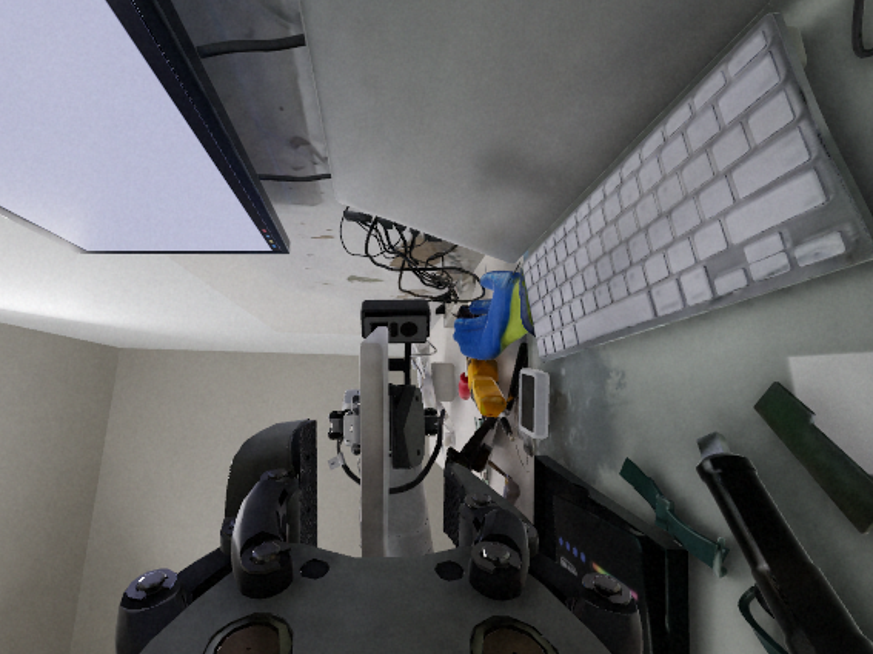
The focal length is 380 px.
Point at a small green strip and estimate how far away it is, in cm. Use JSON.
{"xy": [790, 427], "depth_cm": 16.2}
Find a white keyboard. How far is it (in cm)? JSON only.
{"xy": [661, 214], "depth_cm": 22.9}
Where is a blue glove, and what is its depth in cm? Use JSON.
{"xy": [505, 300], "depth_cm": 48.5}
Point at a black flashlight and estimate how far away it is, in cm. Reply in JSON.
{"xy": [829, 633], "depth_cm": 13.3}
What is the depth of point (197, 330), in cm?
160.5
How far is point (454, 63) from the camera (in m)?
0.257
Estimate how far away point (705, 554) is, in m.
0.202
